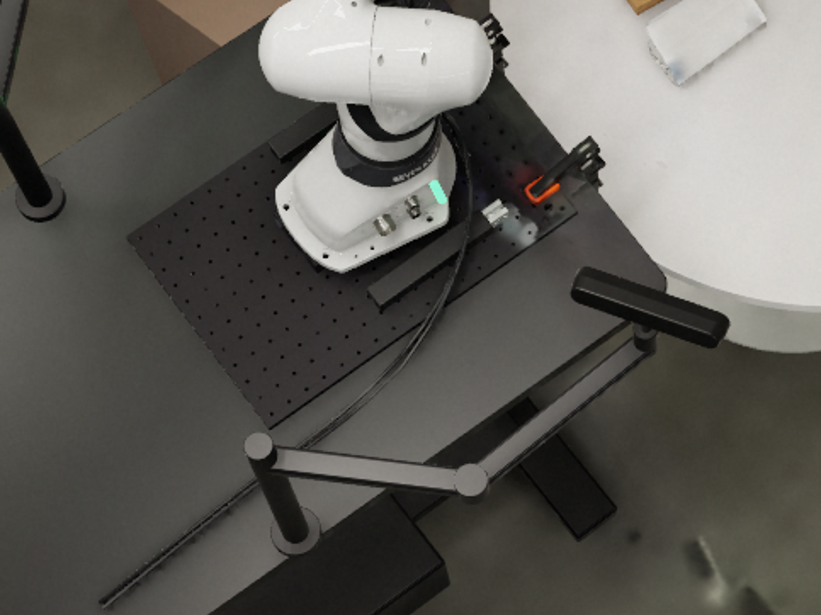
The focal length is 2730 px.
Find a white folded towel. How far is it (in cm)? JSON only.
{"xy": [696, 28], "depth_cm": 369.5}
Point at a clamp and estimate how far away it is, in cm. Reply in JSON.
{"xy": [580, 152], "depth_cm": 335.3}
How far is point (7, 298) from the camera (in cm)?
333.5
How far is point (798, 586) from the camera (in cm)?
425.6
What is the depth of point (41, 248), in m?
3.356
